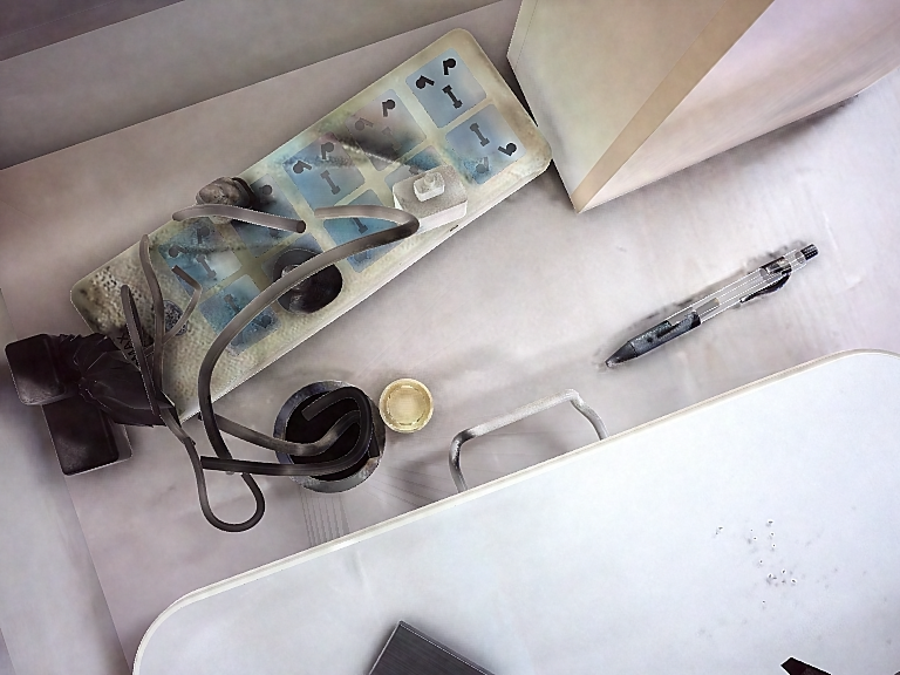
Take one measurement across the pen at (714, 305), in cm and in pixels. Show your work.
Real span ≈ 14.2 cm
Opposite edges: (605, 360), (817, 254)
Span in the image = √((817 - 605)² + (360 - 254)²) = 237 px
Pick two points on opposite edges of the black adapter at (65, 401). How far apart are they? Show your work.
Real span ≈ 8.0 cm
Opposite edges: (28, 337), (104, 467)
Span in the image = √((104 - 28)² + (467 - 337)²) = 151 px
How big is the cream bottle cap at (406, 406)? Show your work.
Real span ≈ 3.1 cm
Opposite edges: (406, 378), (406, 432)
Span in the image = 432 - 378 = 54 px
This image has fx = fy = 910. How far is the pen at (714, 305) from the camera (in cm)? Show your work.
Depth = focal length × real span / span in the image = 910 × 14.2 / 237 = 54.5 cm
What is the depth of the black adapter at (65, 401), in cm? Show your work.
Depth = focal length × real span / span in the image = 910 × 8.0 / 151 = 48.2 cm
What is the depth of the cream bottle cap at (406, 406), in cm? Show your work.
Depth = focal length × real span / span in the image = 910 × 3.1 / 54 = 52.2 cm
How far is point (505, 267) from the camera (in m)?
0.539
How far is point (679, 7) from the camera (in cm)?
30.5
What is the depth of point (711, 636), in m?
0.472
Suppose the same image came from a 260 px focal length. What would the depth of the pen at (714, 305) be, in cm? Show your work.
Depth = focal length × real span / span in the image = 260 × 14.2 / 237 = 15.6 cm
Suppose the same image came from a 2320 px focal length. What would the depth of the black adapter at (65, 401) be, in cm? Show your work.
Depth = focal length × real span / span in the image = 2320 × 8.0 / 151 = 122.9 cm
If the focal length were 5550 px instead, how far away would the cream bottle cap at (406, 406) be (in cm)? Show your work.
Depth = focal length × real span / span in the image = 5550 × 3.1 / 54 = 318.6 cm
